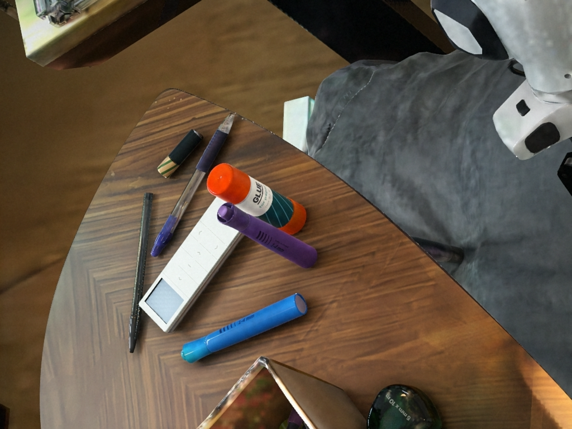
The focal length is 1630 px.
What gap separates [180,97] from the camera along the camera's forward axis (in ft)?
4.865

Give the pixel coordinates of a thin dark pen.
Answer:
[144, 242]

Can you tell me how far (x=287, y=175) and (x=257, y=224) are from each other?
120mm

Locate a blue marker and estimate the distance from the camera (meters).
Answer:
(263, 317), 1.327 meters

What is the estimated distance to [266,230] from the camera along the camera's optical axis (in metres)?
1.282

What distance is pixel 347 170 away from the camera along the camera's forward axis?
196.0 centimetres

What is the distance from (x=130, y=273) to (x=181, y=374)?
0.118 meters

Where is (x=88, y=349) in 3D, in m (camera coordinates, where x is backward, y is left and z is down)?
(-1.450, 0.176, 0.121)

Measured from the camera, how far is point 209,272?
4.519ft

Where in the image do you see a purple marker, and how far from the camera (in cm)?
(256,227), 127.2 cm

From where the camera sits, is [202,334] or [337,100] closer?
[202,334]

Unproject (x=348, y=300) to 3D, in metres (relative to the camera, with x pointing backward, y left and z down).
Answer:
(-1.306, -0.050, 0.069)

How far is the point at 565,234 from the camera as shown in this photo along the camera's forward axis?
5.799 feet

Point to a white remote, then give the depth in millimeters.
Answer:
(215,242), 1383 millimeters

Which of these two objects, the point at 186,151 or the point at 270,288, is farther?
the point at 186,151

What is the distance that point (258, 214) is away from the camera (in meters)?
1.318

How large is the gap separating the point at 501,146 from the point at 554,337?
9.25 inches

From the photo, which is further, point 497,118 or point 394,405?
point 497,118

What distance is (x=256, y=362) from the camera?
3.933 ft

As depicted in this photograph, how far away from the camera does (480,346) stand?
4.019ft

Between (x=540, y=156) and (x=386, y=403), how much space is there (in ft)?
2.100
